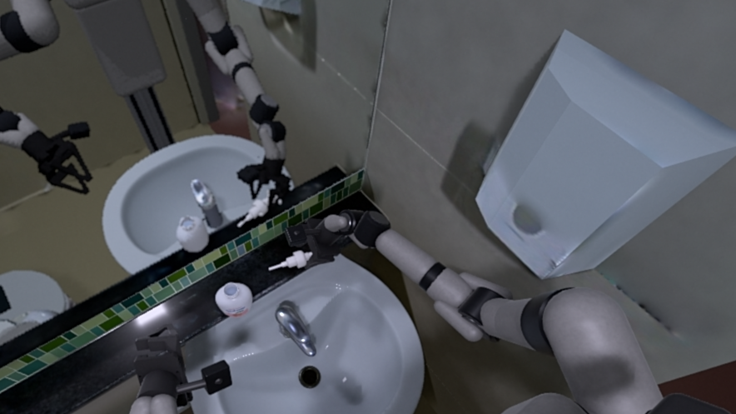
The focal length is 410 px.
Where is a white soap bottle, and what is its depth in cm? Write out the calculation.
Location: (236, 293)
Edge pixels: (215, 300), (252, 300)
Size in the image = 252 − 215 = 37 px
Real size ≈ 8.5 cm
Depth = focal length × real size ÷ size in the image = 410 × 8.5 ÷ 37 = 94.2 cm
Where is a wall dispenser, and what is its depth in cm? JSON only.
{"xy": [673, 104], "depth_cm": 44.7}
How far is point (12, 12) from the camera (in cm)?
44.2
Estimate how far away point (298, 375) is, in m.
1.166
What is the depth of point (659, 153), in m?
0.412
